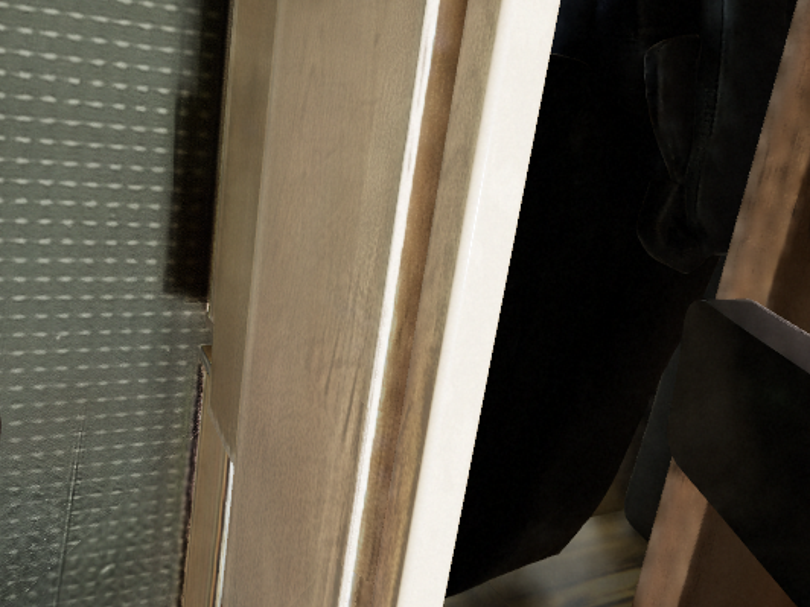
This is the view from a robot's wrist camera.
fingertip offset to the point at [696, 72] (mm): right by 174; up by 20; forward by 243
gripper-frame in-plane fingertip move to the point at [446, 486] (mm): right by 41; down by 112
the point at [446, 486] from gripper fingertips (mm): 163
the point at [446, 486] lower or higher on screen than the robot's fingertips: lower
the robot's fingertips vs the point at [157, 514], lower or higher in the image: higher
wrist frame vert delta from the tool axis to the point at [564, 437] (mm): down by 192
